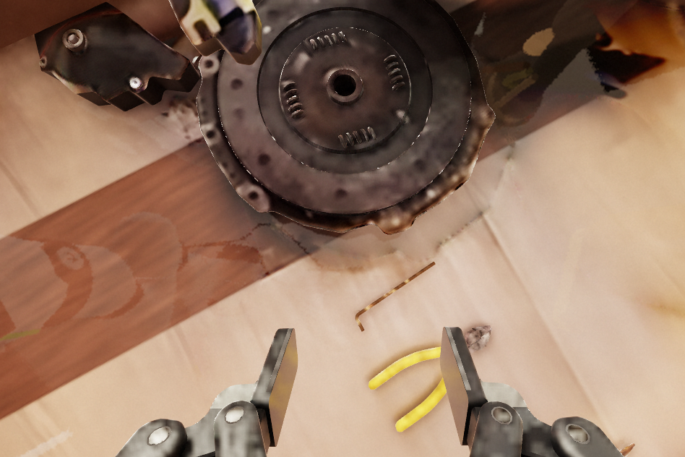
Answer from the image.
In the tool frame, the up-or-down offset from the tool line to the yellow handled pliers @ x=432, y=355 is 11.4 centimetres down.
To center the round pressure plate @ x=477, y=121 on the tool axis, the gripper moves 9.4 centimetres right and 8.1 centimetres up.
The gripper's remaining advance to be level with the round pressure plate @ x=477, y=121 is 18.0 centimetres.
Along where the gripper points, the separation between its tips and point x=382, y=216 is 14.0 centimetres.
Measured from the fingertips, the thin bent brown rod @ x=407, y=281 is 16.3 centimetres away.
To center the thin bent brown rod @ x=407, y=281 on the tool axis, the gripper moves 3.6 centimetres right and 5.9 centimetres down.
